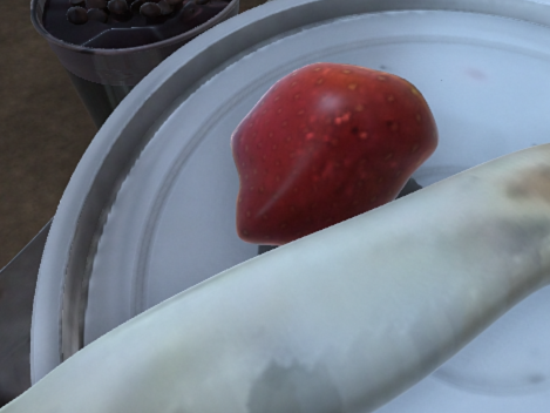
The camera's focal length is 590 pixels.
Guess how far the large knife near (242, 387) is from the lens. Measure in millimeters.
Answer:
83 mm
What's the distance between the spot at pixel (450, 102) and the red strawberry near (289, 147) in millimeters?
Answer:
62 mm
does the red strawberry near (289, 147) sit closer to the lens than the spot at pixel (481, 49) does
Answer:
Yes
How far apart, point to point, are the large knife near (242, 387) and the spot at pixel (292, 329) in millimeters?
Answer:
12 mm
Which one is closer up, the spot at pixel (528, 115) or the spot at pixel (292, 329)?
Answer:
The spot at pixel (292, 329)
